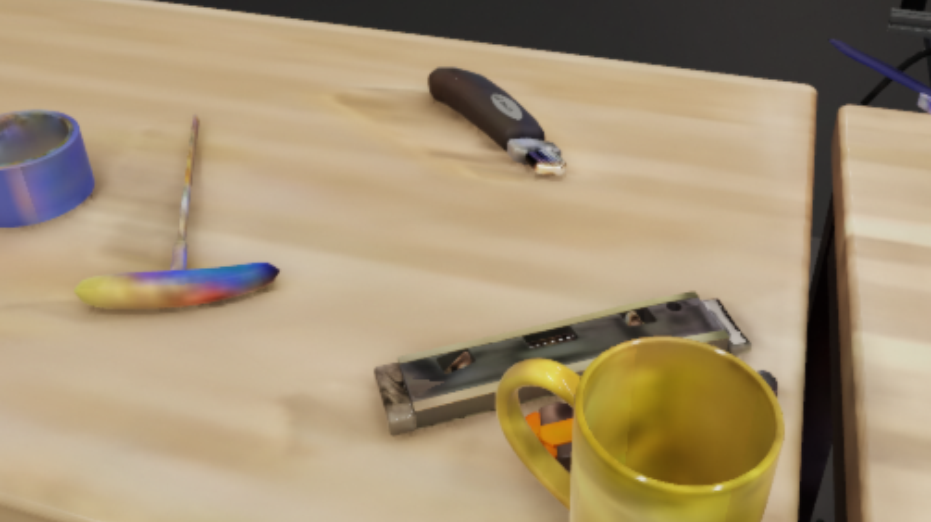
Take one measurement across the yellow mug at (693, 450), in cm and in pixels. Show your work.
True size ≈ 10.2 cm
Edge pixels: (570, 514), (780, 407)
Size in pixels = √((780 - 570)² + (514 - 407)²) = 236 px
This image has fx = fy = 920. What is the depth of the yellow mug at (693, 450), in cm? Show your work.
Distance from the camera = focal length × true size / size in pixels = 920 × 10.2 / 236 = 39.8 cm
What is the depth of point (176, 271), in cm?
58.4
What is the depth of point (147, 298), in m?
0.577
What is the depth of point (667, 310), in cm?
56.4
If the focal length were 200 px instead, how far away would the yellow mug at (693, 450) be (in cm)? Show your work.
Distance from the camera = focal length × true size / size in pixels = 200 × 10.2 / 236 = 8.6 cm
